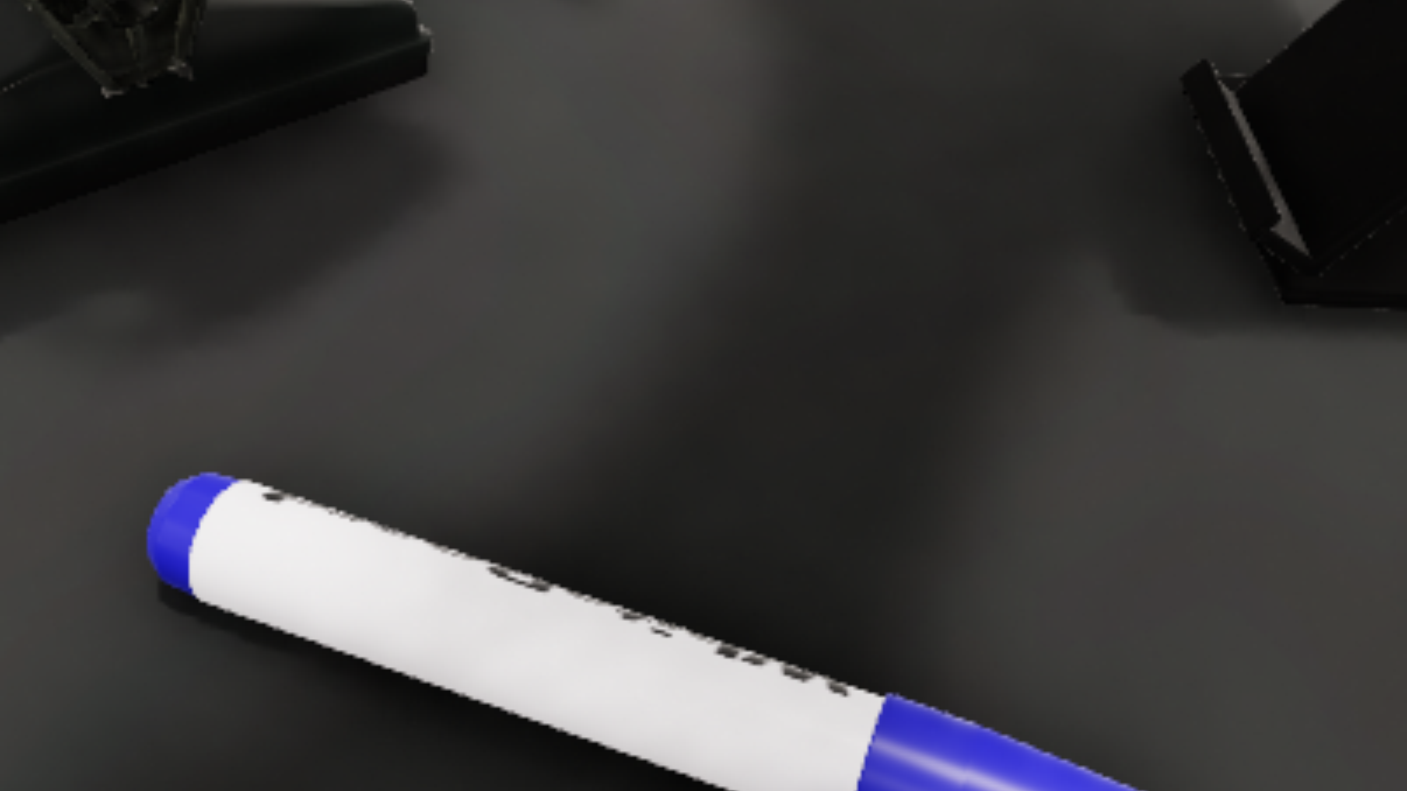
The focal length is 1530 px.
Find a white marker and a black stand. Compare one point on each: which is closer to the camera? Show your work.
White marker: pixel (642, 680), depth: about 18.5 cm
Black stand: pixel (1377, 110), depth: about 28.7 cm
Compare the depths: 18.5 < 28.7
Closer: white marker
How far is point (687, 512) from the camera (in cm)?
22.7
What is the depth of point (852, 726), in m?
0.183
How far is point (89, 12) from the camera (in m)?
0.223
